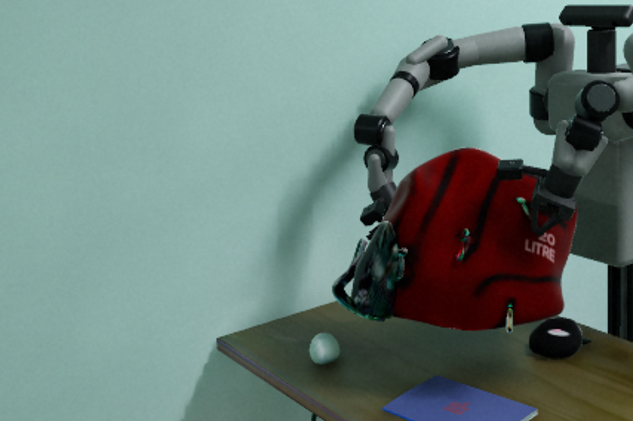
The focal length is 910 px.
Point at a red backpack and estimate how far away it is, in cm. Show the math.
Position in the image: (436, 221)
Endpoints: (378, 227), (569, 255)
Apparent size = √((569 − 378)² + (255 − 227)²) = 193 px
Physical size ≈ 35.6 cm
Distance = focal length × physical size ÷ apparent size = 910 × 35.6 ÷ 193 = 167.9 cm
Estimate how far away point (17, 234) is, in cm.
162.3
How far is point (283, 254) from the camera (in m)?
1.955
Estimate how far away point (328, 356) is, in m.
1.717
